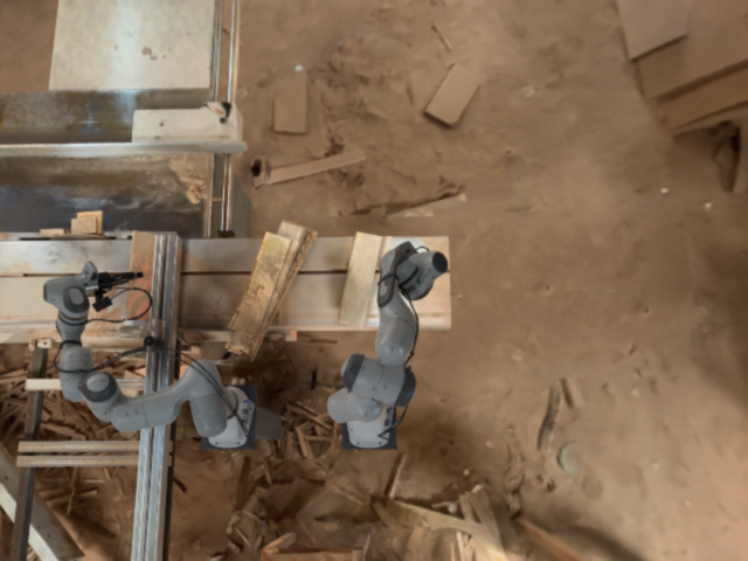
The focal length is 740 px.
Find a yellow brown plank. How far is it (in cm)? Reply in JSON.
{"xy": [263, 274], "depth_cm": 268.7}
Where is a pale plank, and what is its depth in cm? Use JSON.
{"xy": [353, 310], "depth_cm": 279.7}
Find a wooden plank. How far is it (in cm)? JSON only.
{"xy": [295, 234], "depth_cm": 273.7}
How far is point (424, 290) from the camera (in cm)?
232.5
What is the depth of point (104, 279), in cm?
268.2
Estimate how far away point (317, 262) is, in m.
2.864
